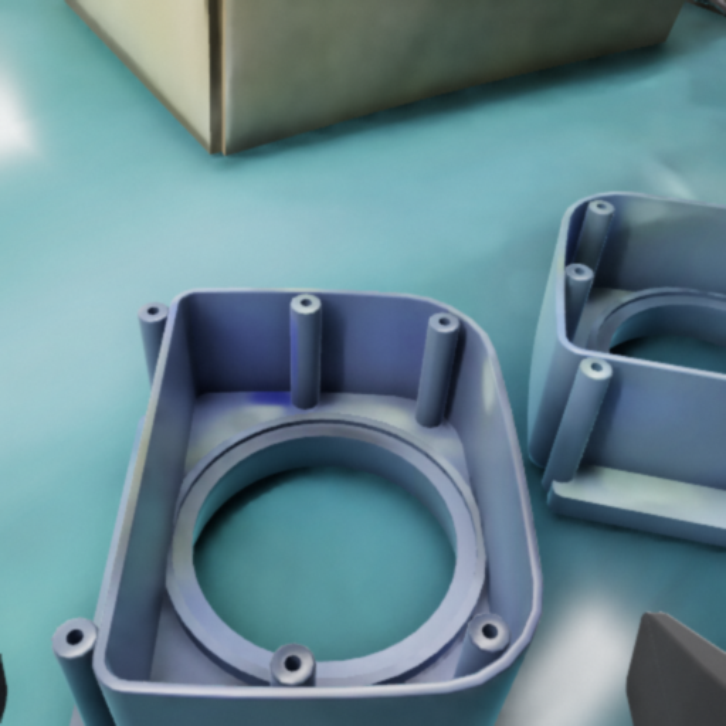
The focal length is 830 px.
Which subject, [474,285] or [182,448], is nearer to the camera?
[182,448]

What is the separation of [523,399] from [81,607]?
4.06 inches

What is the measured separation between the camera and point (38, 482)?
0.546ft

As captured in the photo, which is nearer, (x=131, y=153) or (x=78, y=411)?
(x=78, y=411)

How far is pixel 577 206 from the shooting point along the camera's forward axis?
18.4 cm

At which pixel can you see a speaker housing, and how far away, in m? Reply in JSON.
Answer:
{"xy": [311, 375], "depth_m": 0.165}

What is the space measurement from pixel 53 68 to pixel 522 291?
0.630ft

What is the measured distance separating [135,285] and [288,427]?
0.073 m

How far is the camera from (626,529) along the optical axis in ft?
0.544

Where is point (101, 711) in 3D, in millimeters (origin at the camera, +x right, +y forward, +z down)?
(-36, 114, 48)

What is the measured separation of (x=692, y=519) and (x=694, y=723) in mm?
72

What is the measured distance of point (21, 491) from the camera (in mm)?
165

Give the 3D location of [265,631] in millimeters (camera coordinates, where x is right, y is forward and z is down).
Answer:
(-17, 146, 47)

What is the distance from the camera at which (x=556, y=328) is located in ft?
0.506

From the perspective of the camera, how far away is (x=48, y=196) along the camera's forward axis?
23.9 cm

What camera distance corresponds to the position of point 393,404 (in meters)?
0.173

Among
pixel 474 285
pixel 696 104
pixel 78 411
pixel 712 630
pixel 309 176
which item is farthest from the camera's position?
pixel 696 104

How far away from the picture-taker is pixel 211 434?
165 mm
